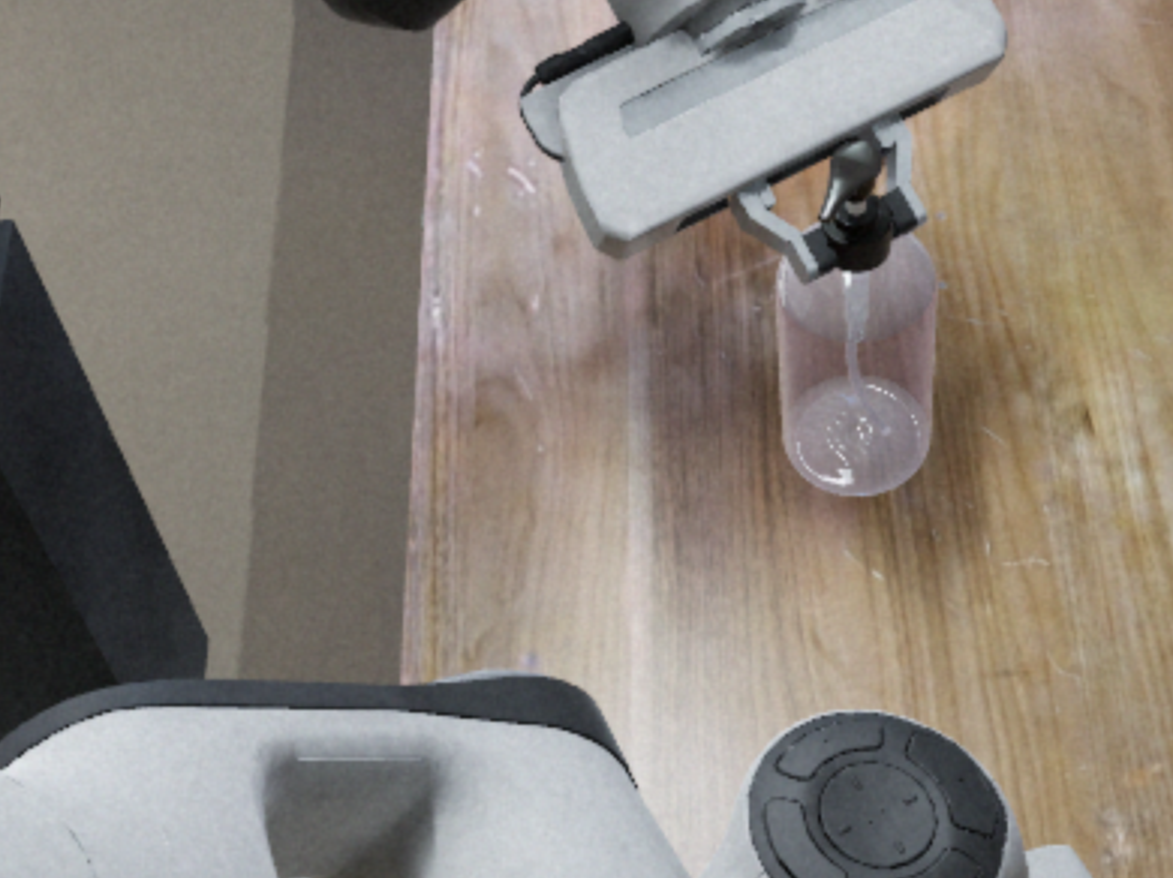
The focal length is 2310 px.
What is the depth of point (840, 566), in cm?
109.9
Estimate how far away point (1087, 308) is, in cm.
116.8
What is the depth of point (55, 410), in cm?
135.1
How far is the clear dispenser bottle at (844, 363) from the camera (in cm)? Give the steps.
Actual size ≈ 6.9 cm
Edges: (779, 363), (935, 363)
Apparent size = 935 − 779 = 156 px
Distance = focal length × actual size ÷ apparent size = 2310 × 6.9 ÷ 156 = 102.2 cm
